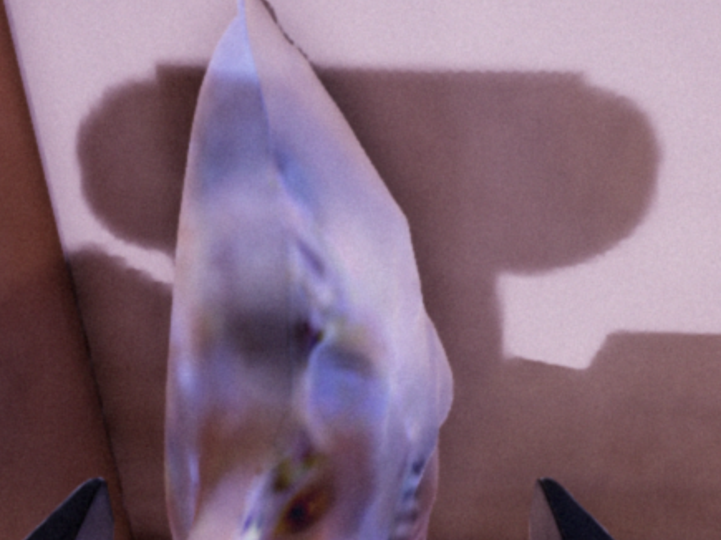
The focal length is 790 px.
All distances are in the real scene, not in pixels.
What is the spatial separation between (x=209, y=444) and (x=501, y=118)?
0.200 ft

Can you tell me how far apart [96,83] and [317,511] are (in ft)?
0.229

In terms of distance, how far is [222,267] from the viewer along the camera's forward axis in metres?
0.080

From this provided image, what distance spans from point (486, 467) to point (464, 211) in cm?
5.2

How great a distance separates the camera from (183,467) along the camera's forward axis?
0.097 m

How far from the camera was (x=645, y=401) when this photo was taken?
5.34 inches

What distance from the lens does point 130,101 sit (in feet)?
0.376

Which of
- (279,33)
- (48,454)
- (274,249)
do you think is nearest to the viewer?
(274,249)

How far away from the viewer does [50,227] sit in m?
0.124

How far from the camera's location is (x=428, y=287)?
12.7 cm

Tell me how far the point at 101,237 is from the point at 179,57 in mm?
33

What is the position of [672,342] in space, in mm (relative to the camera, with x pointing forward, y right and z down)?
(129, 50, 12)

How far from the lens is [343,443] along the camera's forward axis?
0.081 metres

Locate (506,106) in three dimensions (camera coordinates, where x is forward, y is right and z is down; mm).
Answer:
(112, 21, -23)

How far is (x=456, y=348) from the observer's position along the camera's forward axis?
133 mm

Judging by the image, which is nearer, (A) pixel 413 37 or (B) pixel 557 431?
(A) pixel 413 37

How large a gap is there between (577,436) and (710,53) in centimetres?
6.8

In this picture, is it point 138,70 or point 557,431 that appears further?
point 557,431

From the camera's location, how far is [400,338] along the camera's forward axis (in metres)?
0.089

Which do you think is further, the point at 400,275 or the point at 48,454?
the point at 48,454

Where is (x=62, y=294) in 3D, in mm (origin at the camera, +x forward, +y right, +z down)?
(128, -49, 4)

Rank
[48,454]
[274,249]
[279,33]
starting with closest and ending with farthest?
[274,249], [279,33], [48,454]
